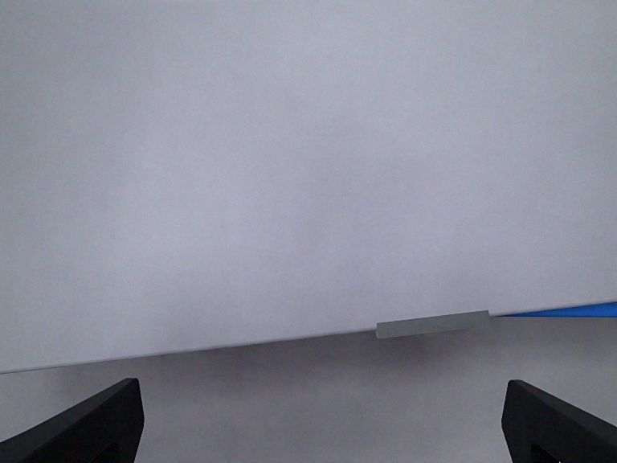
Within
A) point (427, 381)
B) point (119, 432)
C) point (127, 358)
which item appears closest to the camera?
point (119, 432)

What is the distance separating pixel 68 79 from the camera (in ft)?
0.62

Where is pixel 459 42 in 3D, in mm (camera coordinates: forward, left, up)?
(191, -62, 77)

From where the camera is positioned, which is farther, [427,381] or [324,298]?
[427,381]

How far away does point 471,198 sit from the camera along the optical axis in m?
0.19

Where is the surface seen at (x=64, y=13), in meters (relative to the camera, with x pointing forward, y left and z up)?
(0.193, 0.101, 0.090)

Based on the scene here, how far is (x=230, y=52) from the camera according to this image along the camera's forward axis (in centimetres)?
19.1

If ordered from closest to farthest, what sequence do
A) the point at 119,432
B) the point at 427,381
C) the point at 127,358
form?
the point at 119,432, the point at 127,358, the point at 427,381

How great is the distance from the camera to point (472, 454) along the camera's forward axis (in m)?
0.24

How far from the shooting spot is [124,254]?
7.30 inches

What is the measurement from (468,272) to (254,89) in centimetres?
11.3

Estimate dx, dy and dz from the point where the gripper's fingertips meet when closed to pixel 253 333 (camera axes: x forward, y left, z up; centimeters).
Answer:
(6.8, 2.5, 0.1)

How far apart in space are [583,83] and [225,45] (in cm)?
14.6

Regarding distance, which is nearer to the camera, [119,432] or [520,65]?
[119,432]

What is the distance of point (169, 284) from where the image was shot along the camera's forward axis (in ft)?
0.60

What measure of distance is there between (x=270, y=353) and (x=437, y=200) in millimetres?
119

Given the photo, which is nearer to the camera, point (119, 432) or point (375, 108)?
point (119, 432)

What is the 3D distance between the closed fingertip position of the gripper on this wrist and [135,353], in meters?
0.10

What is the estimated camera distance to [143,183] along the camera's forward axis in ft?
0.61

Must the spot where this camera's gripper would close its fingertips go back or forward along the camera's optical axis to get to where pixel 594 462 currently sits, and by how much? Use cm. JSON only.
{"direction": "back", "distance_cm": 3.5}

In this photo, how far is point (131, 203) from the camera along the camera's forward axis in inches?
7.35

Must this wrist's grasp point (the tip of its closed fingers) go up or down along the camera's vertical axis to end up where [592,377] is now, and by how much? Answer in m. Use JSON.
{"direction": "down", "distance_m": 0.034}

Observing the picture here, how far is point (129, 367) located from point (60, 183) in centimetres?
10.6

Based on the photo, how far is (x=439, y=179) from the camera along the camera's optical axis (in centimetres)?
18.7

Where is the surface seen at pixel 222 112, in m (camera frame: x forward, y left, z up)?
(0.189, 0.035, 0.048)

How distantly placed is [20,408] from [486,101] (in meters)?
0.27

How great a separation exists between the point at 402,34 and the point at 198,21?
0.275ft
